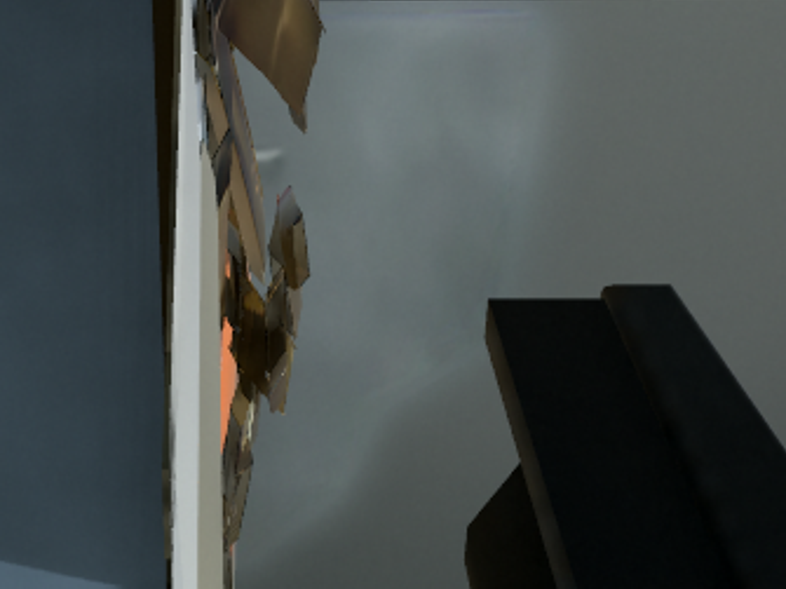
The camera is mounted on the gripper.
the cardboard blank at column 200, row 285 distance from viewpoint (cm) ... 18.2
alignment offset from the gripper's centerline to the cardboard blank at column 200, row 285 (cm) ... 0.1 to the right, 3.1 down
